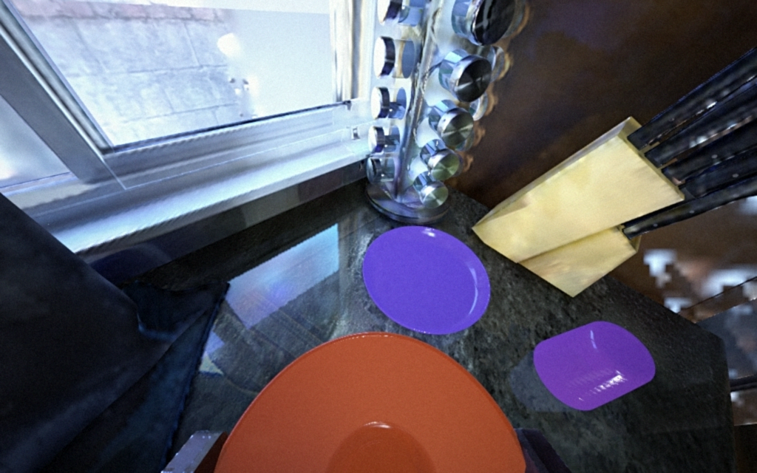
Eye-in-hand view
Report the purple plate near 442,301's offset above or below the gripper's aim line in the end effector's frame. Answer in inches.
down: 2.3 in
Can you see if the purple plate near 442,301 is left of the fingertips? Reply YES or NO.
NO
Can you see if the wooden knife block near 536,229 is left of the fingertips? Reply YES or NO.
NO
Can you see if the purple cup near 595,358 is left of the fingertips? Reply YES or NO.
NO
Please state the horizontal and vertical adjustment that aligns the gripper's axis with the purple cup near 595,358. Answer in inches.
right: 8.3 in; down: 2.8 in
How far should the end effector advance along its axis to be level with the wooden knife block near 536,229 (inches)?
11.2 in
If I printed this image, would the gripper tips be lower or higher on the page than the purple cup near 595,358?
lower
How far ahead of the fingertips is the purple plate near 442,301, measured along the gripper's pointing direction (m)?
0.263 m
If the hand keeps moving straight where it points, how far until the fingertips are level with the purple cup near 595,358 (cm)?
15.1 cm
